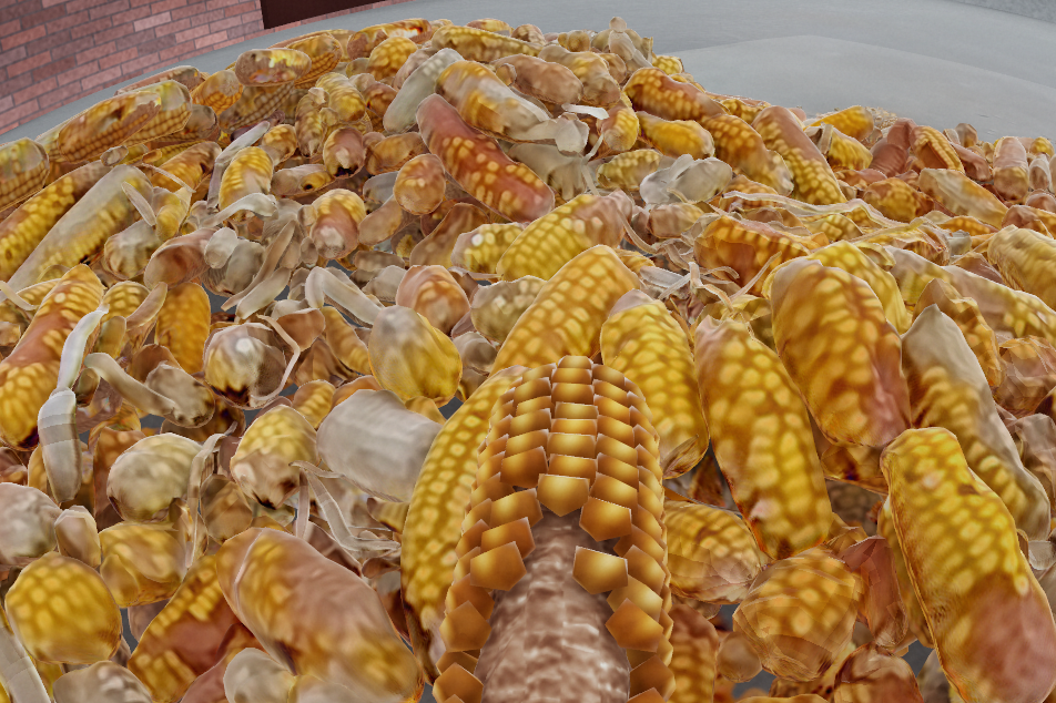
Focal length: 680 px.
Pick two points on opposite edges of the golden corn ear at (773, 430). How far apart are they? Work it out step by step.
Actual size ≈ 3.1 cm
Edges: (712, 446), (809, 421)
Apparent size = √((809 - 712)² + (446 - 421)²) = 100 px
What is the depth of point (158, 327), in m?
0.30
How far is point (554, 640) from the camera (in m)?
0.09
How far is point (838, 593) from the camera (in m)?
0.15
